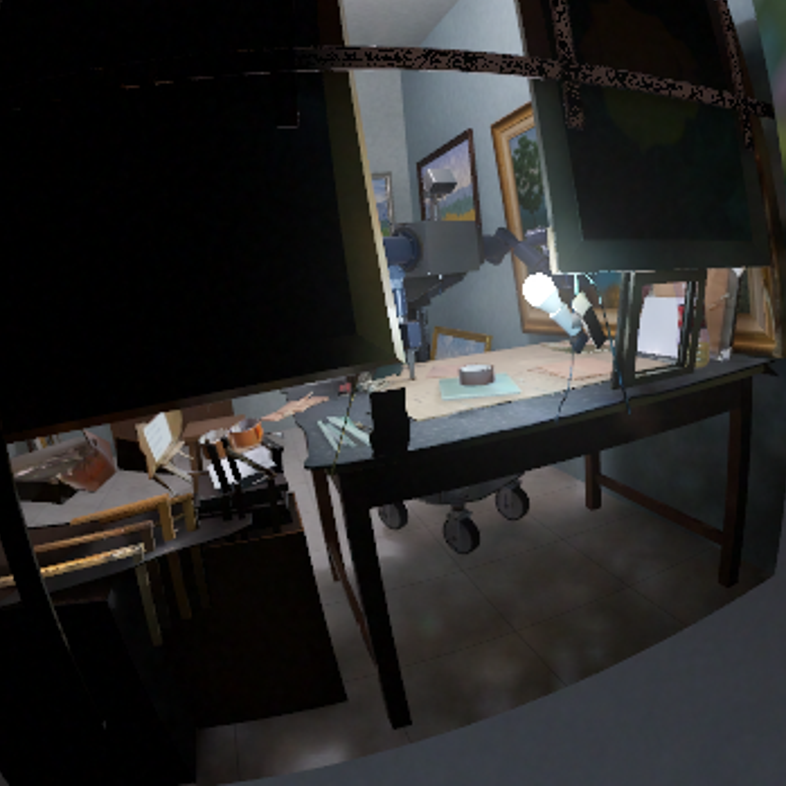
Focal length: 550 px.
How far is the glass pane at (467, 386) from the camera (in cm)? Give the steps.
Actual span ≈ 19.9 cm
Endpoints: (439, 389), (513, 382)
Apparent span = √((513 − 439)² + (389 − 382)²) = 74 px
Distance = focal length × actual span / apparent span = 550 × 19.9 / 74 = 147.9 cm
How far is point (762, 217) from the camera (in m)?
1.362
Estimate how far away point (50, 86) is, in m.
0.692
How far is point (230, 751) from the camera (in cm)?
103.6
